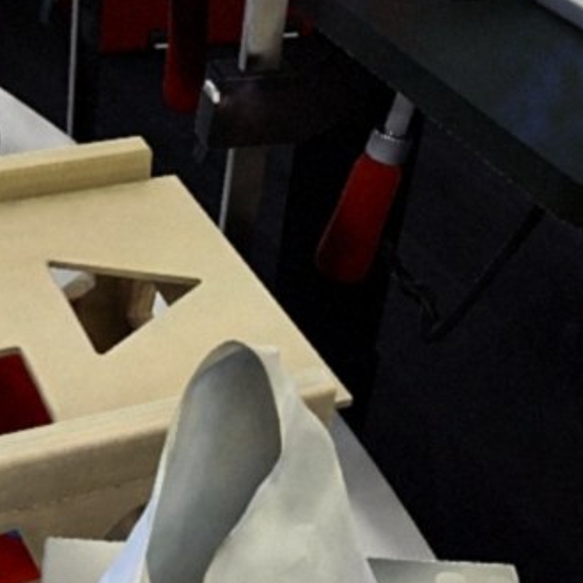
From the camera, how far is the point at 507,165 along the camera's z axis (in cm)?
43.9

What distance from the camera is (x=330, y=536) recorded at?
0.793 feet

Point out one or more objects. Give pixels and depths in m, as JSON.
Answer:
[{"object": "tissue", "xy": [279, 578], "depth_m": 0.229}]

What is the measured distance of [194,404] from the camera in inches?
8.87

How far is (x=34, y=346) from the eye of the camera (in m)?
0.34

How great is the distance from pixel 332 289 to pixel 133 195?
1.118 feet

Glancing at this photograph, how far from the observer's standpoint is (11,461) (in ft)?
0.93

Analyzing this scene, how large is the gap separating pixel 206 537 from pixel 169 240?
0.16 meters

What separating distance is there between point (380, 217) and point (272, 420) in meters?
0.38

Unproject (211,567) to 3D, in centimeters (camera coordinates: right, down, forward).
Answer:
(-1.4, 5.0, 22.0)

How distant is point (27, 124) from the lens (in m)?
0.71

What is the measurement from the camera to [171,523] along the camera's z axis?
23.9 centimetres

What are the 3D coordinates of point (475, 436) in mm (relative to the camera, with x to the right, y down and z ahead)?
(249, 199, 1704)

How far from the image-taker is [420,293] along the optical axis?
55.4 centimetres
